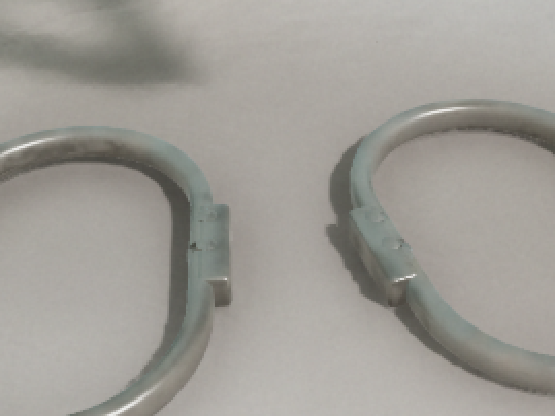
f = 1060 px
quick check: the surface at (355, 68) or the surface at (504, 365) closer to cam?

The surface at (504, 365).

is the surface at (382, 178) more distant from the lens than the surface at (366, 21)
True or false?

False.

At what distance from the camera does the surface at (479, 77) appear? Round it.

7 inches.

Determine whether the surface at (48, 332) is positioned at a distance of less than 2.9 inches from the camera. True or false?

False.

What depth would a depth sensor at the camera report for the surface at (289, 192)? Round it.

6 inches.

